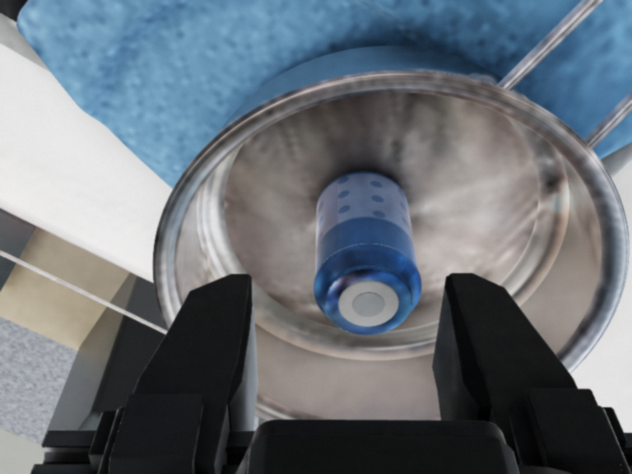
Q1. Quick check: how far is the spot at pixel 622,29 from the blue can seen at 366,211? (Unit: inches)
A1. The segment joining the spot at pixel 622,29 and the blue can seen at 366,211 has a length of 2.5 in.

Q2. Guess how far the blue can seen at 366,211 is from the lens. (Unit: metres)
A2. From where the picture was taken, the blue can seen at 366,211 is about 0.155 m away.

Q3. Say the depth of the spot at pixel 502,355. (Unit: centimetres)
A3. Along the camera's viewing axis, the spot at pixel 502,355 is 12.2 cm out.

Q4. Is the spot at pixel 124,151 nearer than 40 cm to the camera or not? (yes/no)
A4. Yes

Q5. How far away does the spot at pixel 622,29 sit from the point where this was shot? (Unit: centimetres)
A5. In camera coordinates, the spot at pixel 622,29 has a depth of 15.2 cm.

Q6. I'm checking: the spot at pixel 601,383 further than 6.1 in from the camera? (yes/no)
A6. Yes

